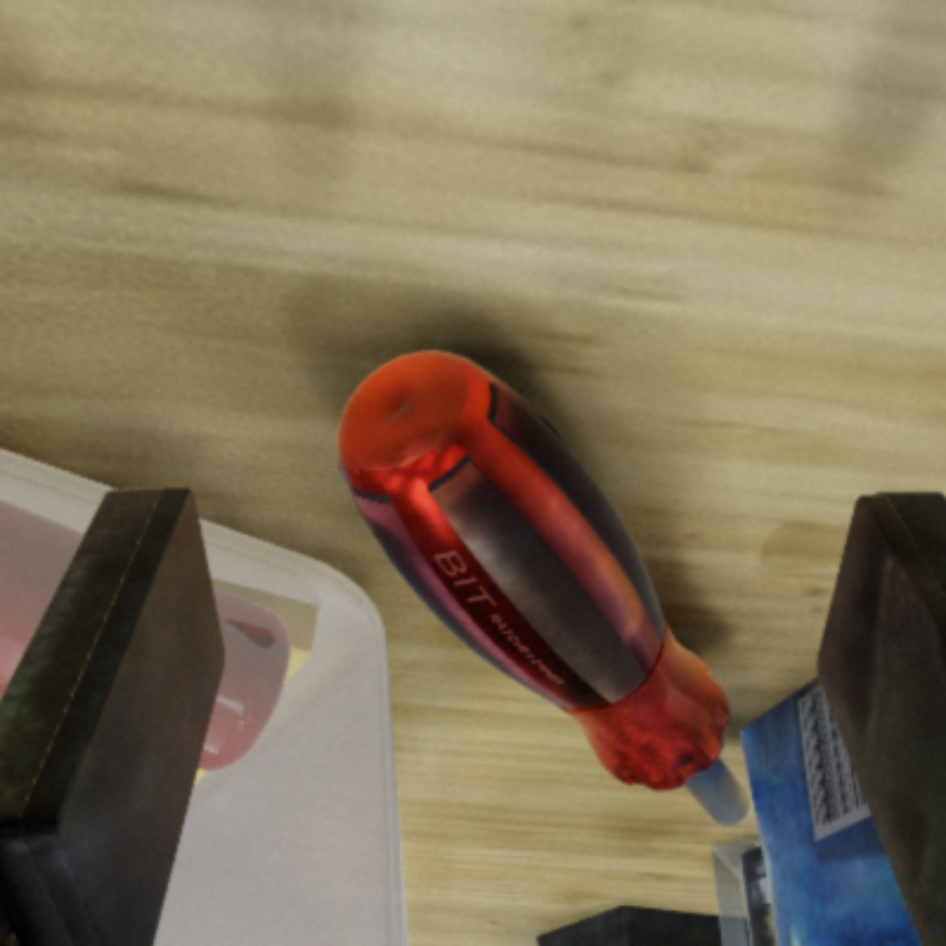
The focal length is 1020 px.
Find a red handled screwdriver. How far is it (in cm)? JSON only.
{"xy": [594, 646], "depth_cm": 15.2}
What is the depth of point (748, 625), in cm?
20.6
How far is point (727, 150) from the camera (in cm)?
11.9
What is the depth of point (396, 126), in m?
0.118
